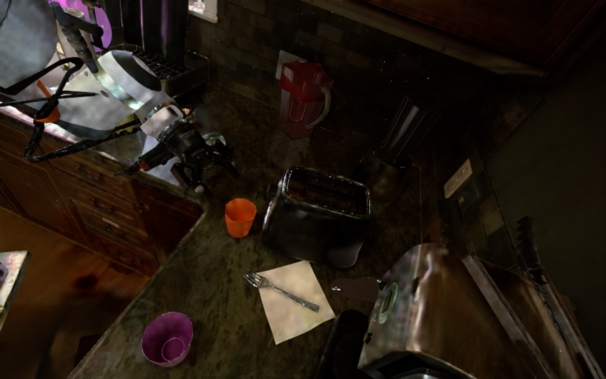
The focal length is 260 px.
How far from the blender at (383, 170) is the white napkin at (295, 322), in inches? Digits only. 21.1
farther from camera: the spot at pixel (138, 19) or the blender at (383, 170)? spot at pixel (138, 19)
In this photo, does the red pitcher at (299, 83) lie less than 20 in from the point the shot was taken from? No.
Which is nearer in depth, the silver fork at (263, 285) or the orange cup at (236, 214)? silver fork
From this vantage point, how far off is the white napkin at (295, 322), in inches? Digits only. 22.4
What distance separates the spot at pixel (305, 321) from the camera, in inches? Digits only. 22.7
